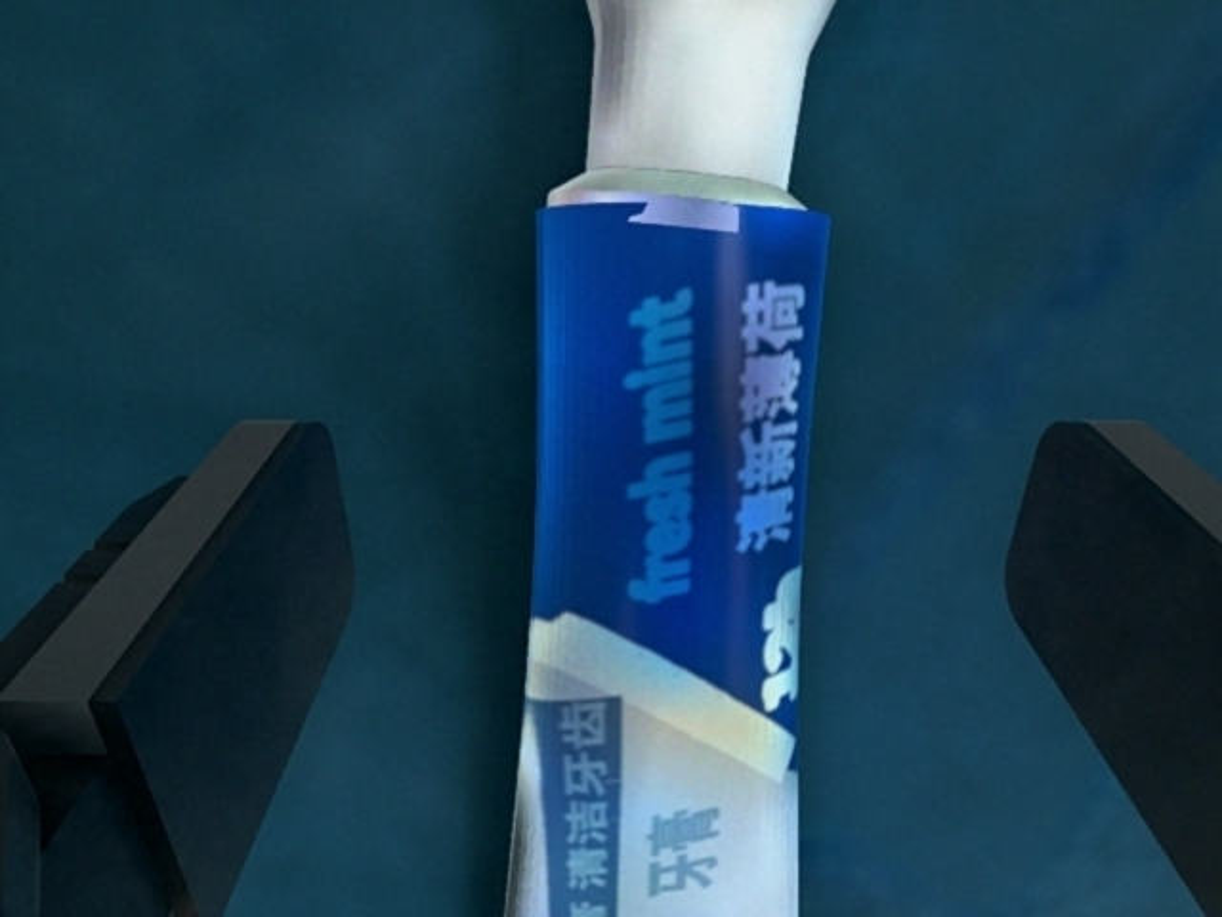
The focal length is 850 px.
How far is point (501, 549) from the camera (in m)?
0.135
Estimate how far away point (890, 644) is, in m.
0.138
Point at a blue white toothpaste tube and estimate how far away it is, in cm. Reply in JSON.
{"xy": [707, 386], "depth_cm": 9.7}
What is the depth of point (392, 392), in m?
0.130
